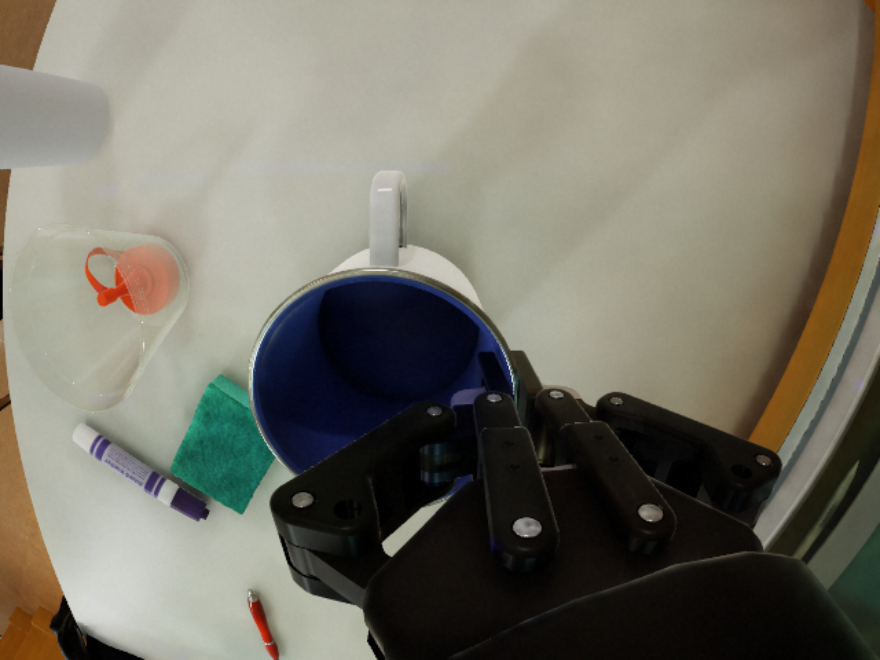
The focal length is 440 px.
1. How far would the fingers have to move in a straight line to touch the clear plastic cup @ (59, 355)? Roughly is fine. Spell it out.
Twenty-three centimetres
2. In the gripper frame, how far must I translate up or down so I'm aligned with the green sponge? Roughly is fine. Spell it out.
Eight centimetres down
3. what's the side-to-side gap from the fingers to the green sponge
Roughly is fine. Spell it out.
Fourteen centimetres to the left
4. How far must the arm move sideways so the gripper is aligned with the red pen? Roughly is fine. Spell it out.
Eighteen centimetres to the left
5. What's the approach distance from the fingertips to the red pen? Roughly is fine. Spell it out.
Six centimetres
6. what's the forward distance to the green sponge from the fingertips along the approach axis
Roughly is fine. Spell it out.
Five centimetres
